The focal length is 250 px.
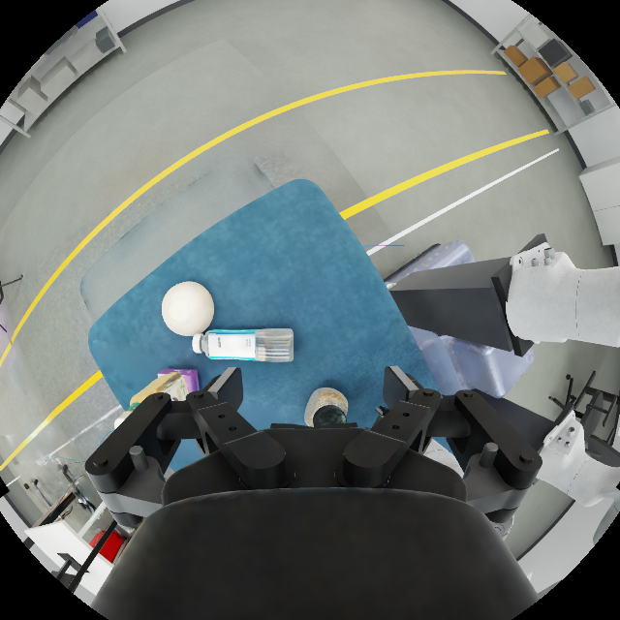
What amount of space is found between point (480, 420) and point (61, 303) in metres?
1.95

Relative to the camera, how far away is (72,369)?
111.6 cm

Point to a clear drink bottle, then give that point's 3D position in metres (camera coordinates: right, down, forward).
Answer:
(270, 348), at (-0.072, 0.070, 0.461)

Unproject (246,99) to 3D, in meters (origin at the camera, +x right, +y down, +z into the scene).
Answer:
(-0.384, -1.276, 1.139)

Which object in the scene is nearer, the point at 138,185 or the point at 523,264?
the point at 523,264

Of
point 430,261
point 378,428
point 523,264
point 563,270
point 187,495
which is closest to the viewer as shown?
point 187,495

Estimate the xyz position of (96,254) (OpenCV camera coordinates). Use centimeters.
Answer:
(-125.8, -32.8, 110.5)

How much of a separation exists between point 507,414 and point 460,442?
31.68 inches

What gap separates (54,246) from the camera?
1055 millimetres

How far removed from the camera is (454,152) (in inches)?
50.62

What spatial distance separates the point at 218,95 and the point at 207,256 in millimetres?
1418

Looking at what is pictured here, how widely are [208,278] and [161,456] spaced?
1.530 feet

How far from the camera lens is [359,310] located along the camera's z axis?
53.5cm

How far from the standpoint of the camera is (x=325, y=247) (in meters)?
0.52

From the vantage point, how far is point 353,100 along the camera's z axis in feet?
3.94

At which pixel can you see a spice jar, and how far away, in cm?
[327,396], 47.1 cm

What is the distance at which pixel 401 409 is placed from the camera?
80 mm

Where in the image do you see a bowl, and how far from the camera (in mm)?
[195, 312], 450 mm

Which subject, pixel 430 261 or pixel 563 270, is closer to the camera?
pixel 563 270

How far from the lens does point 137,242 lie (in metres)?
1.13
